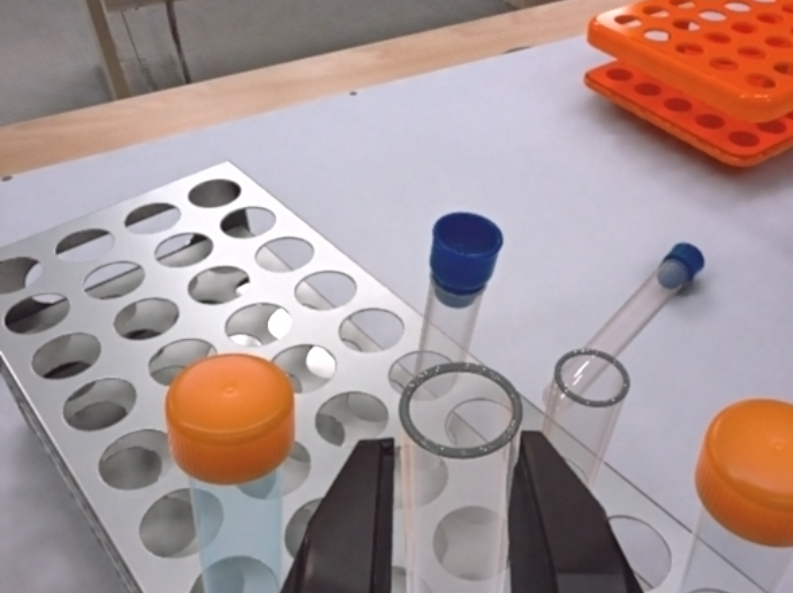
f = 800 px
Prompt: How far must I translate sideways so my jaws align with the orange plastic tube rack at x=735, y=112 in cm?
Response: 14.4 centimeters to the right.

Prompt: So how far away from us is the blue capped clear tube at x=439, y=343 in this picture in cm?
Response: Approximately 19.6 centimeters.

Prompt: Please check if the fingers are aligned to the blue capped clear tube at x=439, y=343 within 3.6 centimeters. True or false?
Response: False.

